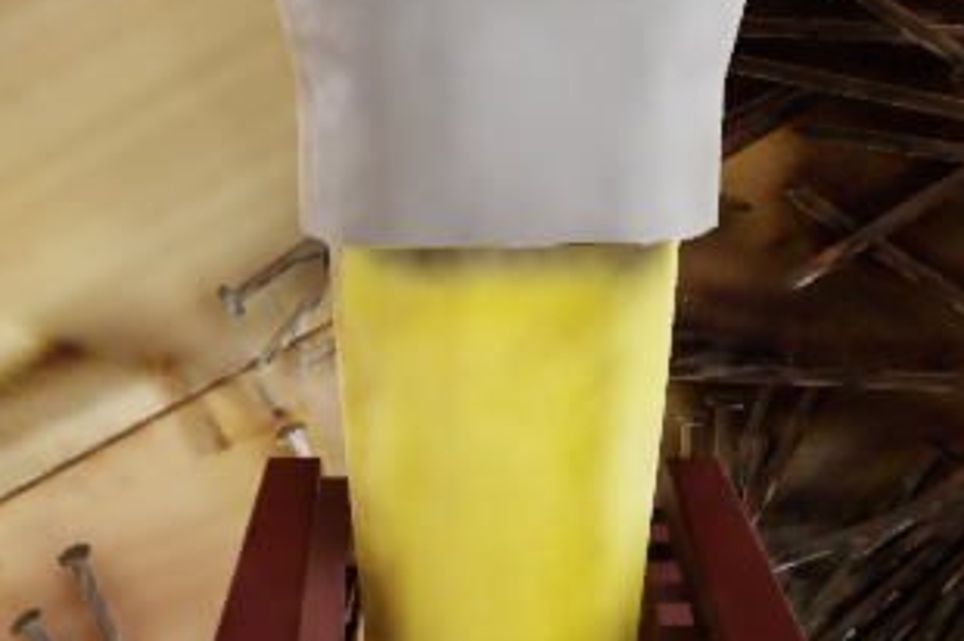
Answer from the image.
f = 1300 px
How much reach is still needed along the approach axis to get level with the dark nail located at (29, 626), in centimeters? Roughly 8.8 cm ahead of the tips.
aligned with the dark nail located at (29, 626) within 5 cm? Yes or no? no
